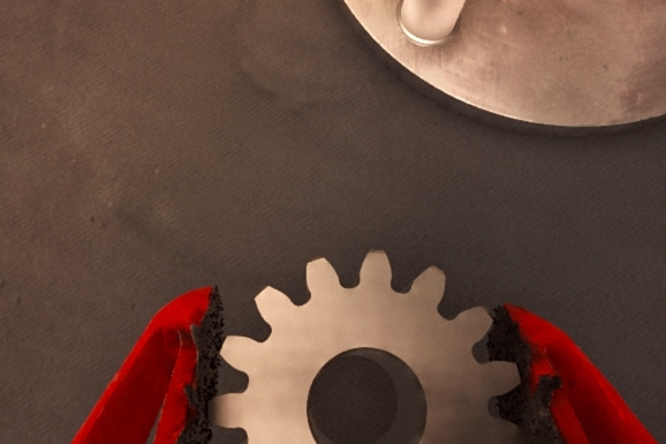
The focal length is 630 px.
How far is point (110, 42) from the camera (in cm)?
17.4
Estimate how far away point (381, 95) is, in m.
0.171
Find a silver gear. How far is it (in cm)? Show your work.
Location: (429, 428)
Edge pixels: (236, 369), (519, 369)
Span in pixels = 519 - 236 = 283 px
True span ~ 3.7 cm
Depth = focal length * true span / span in pixels = 630 * 3.7 / 283 = 8.2 cm
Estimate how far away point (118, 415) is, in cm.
7.6
